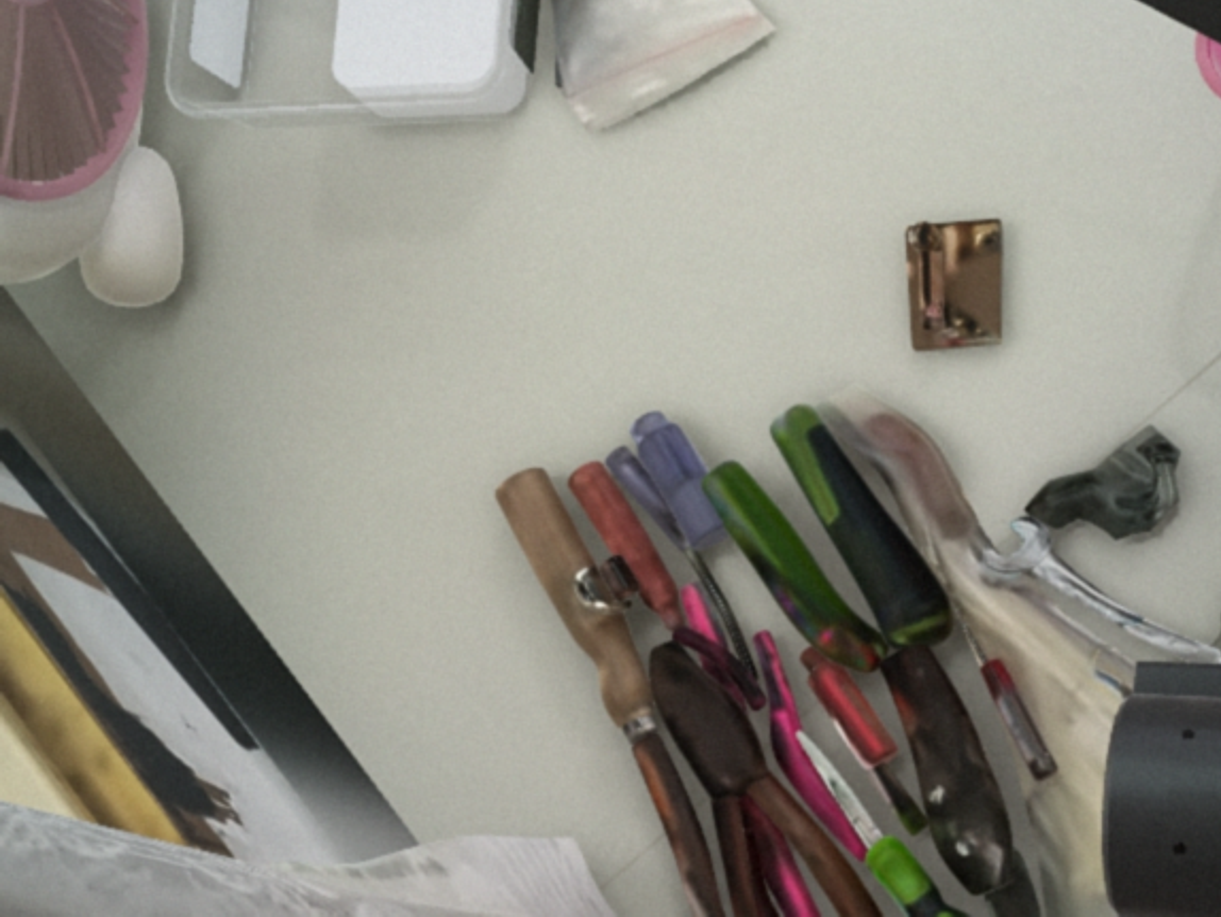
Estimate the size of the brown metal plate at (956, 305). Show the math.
True size ≈ 5.4 cm
Edges: (953, 221), (958, 348)
Apparent size = √((958 - 953)² + (348 - 221)²) = 127 px
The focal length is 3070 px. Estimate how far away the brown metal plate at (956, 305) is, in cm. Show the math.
Distance from the camera = focal length · true size / apparent size = 3070 · 5.4 / 127 = 130.5 cm
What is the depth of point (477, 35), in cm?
132.3
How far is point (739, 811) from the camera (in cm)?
123.4
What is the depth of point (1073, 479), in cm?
122.9
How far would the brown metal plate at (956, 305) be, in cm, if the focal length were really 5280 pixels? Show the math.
Distance from the camera = focal length · true size / apparent size = 5280 · 5.4 / 127 = 224.5 cm
